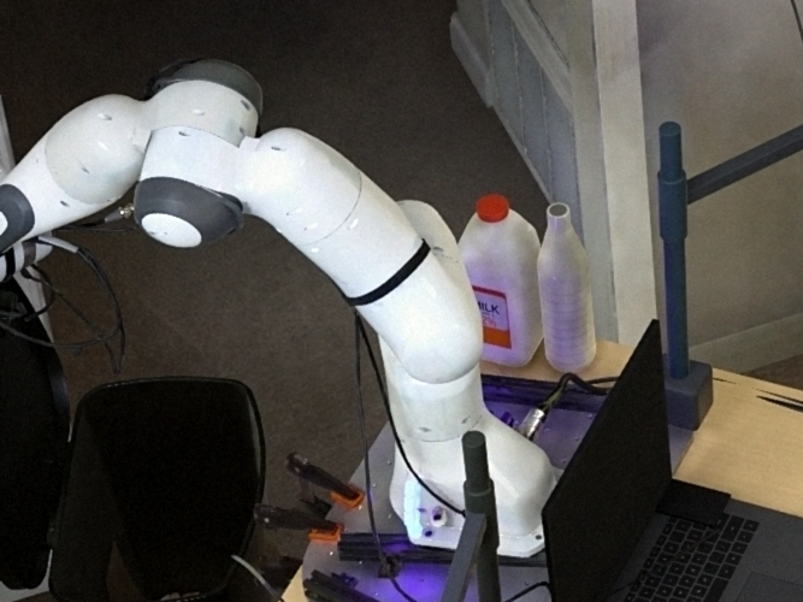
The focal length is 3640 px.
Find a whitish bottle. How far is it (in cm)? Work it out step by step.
Position in the image: (562, 282)
Edge pixels: (539, 290), (590, 285)
Size in the image = sqrt((590 - 539)**2 + (290 - 285)**2) = 51 px
Real size ~ 6.4 cm
Depth = focal length * real size / size in the image = 3640 * 6.4 / 51 = 456.8 cm
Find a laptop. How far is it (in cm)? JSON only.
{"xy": [600, 536], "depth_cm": 421.1}
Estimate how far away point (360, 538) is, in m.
4.37
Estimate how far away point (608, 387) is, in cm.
452.1
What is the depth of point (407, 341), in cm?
407.4
